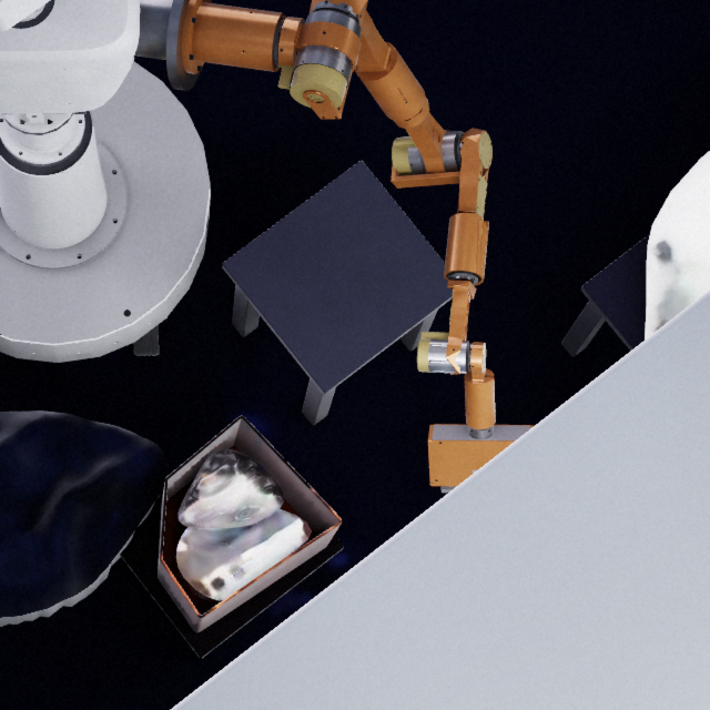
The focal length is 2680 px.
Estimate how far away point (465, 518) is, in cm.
294.8
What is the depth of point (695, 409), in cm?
299.1
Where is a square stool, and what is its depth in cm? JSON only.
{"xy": [316, 266], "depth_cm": 450.2}
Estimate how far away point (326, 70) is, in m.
3.628
